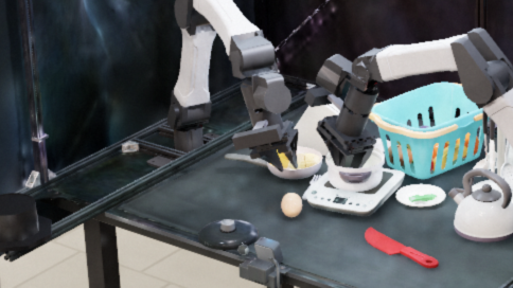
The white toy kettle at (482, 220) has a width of 0.11 m.
